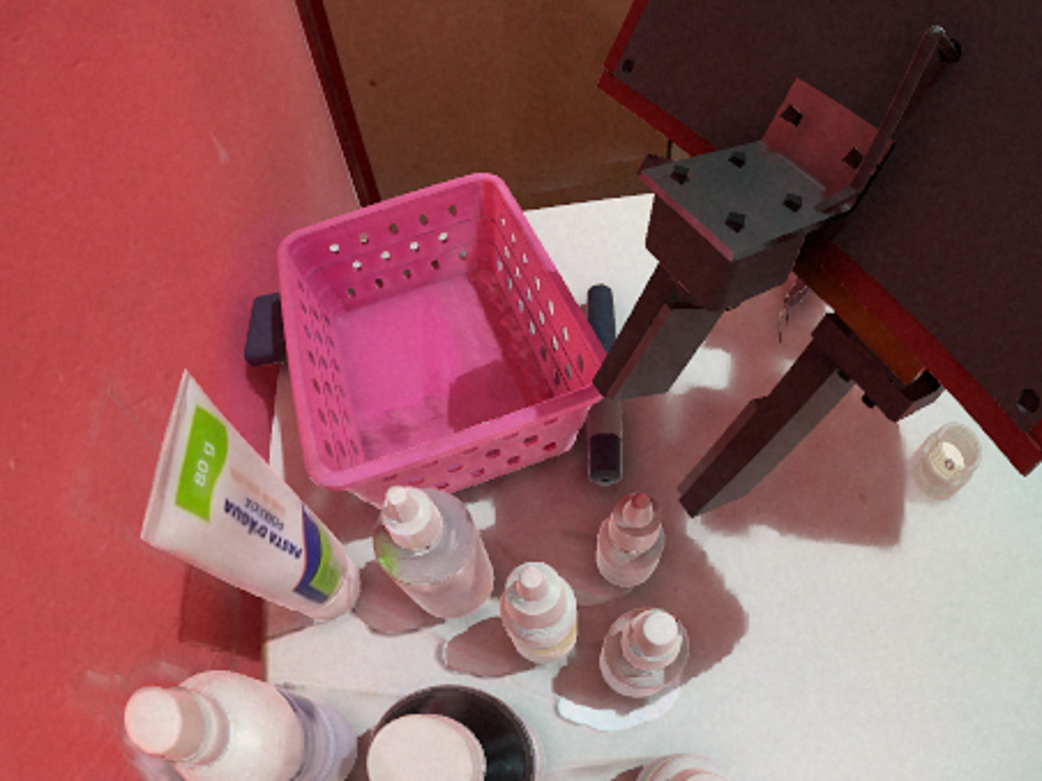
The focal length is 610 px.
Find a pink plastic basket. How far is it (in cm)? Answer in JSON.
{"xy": [374, 406], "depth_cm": 30.1}
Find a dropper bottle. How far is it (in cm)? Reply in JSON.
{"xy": [526, 641], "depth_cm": 17.9}
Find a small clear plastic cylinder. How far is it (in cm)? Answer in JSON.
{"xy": [957, 445], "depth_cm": 23.5}
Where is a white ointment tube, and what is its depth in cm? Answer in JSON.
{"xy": [229, 537], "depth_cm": 16.1}
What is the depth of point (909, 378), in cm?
10.4
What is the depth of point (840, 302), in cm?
11.6
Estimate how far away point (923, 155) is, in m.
0.094
